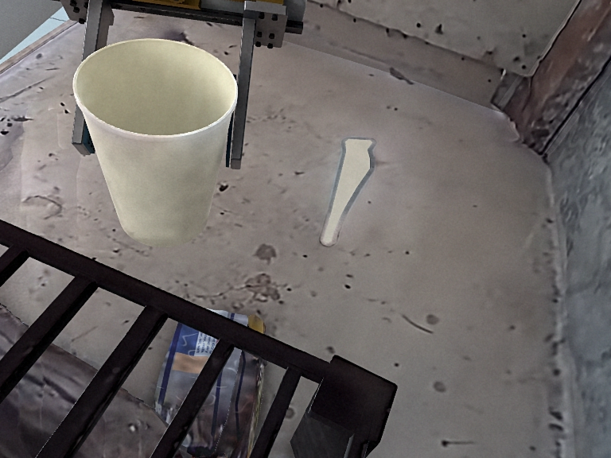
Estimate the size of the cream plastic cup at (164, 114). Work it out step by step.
Actual size ≈ 12.1 cm
Edges: (137, 39), (205, 227)
Apparent size = sqrt((205 - 137)^2 + (227 - 39)^2) = 200 px
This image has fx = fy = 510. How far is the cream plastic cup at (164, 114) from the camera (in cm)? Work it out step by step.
Distance from the camera = focal length * actual size / apparent size = 510 * 12.1 / 200 = 30.9 cm
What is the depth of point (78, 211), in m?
0.507
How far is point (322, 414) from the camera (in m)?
0.267
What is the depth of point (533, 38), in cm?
69.7
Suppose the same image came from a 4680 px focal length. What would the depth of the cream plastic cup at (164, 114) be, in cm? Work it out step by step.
Distance from the camera = focal length * actual size / apparent size = 4680 * 12.1 / 200 = 283.1 cm
